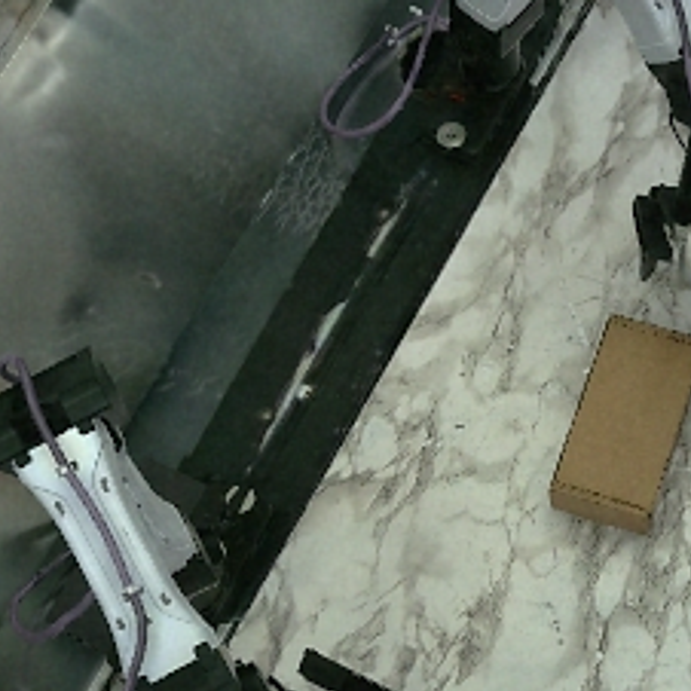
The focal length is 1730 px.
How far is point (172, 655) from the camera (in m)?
1.167
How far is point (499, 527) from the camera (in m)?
1.607
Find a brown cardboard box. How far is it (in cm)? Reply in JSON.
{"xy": [643, 380], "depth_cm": 159.0}
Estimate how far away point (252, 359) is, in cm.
169.5
